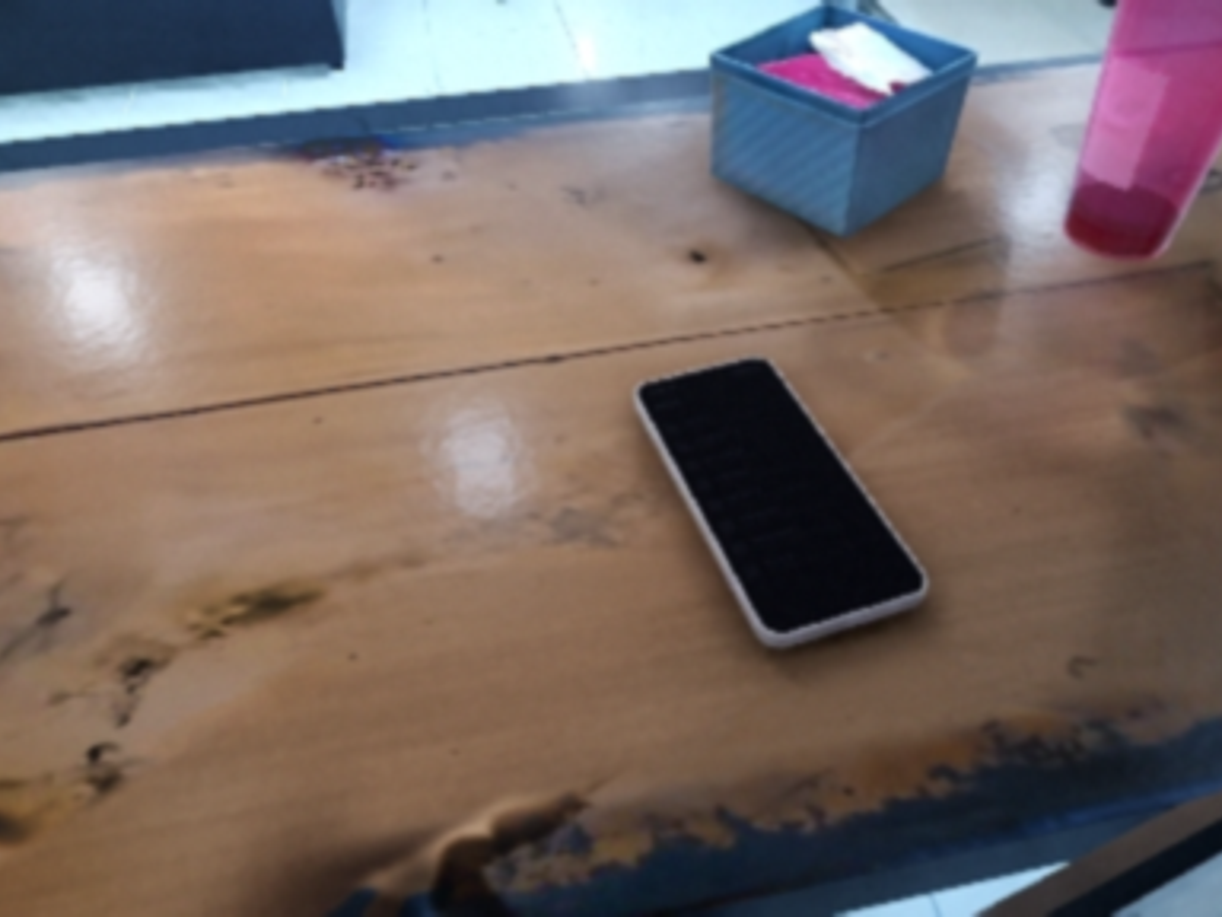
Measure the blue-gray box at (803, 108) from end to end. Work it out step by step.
Physical span ≈ 16.2 cm
Edges: (710, 79), (948, 155)
Apparent span = √((948 − 710)² + (155 − 79)²) = 250 px
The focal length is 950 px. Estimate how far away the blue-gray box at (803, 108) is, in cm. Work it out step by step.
Distance from the camera = focal length × physical span ÷ apparent span = 950 × 16.2 ÷ 250 = 61.6 cm
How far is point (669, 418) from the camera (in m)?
0.46
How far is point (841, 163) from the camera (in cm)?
55.3
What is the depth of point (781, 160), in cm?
58.8
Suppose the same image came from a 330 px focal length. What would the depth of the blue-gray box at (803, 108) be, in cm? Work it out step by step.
Distance from the camera = focal length × physical span ÷ apparent span = 330 × 16.2 ÷ 250 = 21.4 cm
